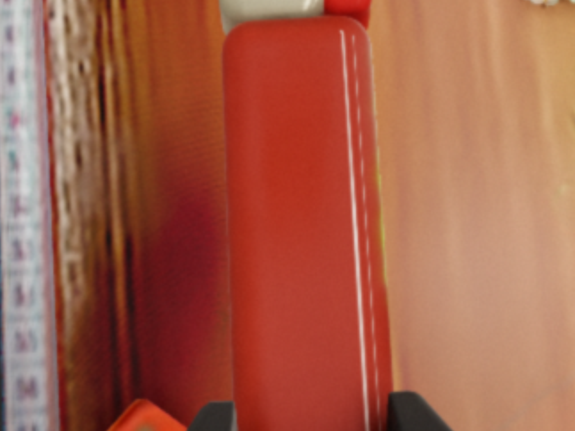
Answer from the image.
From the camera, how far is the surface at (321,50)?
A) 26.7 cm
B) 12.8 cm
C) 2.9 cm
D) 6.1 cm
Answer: B) 12.8 cm
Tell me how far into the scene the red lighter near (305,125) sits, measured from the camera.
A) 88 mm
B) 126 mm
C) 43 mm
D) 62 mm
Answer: B) 126 mm
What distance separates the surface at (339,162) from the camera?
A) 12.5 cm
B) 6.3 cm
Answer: A) 12.5 cm
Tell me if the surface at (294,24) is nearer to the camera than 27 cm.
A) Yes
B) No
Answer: A) Yes
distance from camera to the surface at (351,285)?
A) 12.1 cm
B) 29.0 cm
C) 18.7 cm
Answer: A) 12.1 cm
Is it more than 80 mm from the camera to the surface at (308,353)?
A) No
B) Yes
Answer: B) Yes
